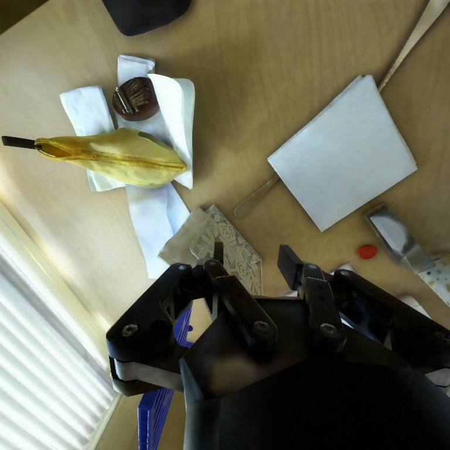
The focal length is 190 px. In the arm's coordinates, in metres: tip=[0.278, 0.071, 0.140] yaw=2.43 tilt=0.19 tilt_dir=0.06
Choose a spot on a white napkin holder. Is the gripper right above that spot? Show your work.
White napkin holder: at (218, 217)
Spot straight below the gripper: (250, 194)
Gap right in the picture ≈ -0.053 m
Gap up in the picture ≈ -0.042 m
Picture right, in the arm's axes = (cos(yaw), sin(yaw)) = (cos(2.43), sin(2.43)) = (-0.757, 0.653)
Picture up, in the arm's axes = (-sin(yaw), cos(yaw)) = (-0.653, -0.757)
Move = gap right × picture right + gap up × picture up = -0.053 × (-0.757, 0.653) + (-0.042) × (-0.653, -0.757) = (0.068, -0.003) m
New position = tip + move = (0.278, 0.071) + (0.068, -0.003) = (0.346, 0.068) m
Length of the move = √(0.068² + (-0.003)²) = 0.068 m
Lined up (within 0.02 m)? 0.068 ≥ 0.02, so no
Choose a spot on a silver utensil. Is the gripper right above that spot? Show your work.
Silver utensil: at (427, 19)
Spot straight below the gripper: (250, 194)
Gap right in the picture ≈ 0.184 m
Gap up in the picture ≈ 0.237 m
Picture right, in the arm's axes = (cos(yaw), sin(yaw)) = (cos(2.43), sin(2.43)) = (-0.757, 0.653)
Picture up, in the arm's axes = (-sin(yaw), cos(yaw)) = (-0.653, -0.757)
Move = gap right × picture right + gap up × picture up = 0.184 × (-0.757, 0.653) + 0.237 × (-0.653, -0.757) = (-0.294, -0.059) m
New position = tip + move = (0.278, 0.071) + (-0.294, -0.059) = (-0.016, 0.012) m
Length of the move = √((-0.294)² + (-0.059)²) = 0.300 m
Lined up (within 0.02 m)? 0.300 ≥ 0.02, so no
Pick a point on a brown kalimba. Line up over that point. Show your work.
Brown kalimba: at (135, 94)
Spot straight below the gripper: (250, 194)
Gap right in the picture ≈ -0.183 m
Gap up in the picture ≈ 0.140 m
Picture right, in the arm's axes = (cos(yaw), sin(yaw)) = (cos(2.43), sin(2.43)) = (-0.757, 0.653)
Picture up, in the arm's axes = (-sin(yaw), cos(yaw)) = (-0.653, -0.757)
Move = gap right × picture right + gap up × picture up = -0.183 × (-0.757, 0.653) + 0.140 × (-0.653, -0.757) = (0.047, -0.225) m
New position = tip + move = (0.278, 0.071) + (0.047, -0.225) = (0.325, -0.154) m
Length of the move = √(0.047² + (-0.225)²) = 0.230 m
Lined up before the move (within 0.02 m)? 0.230 ≥ 0.02, so no
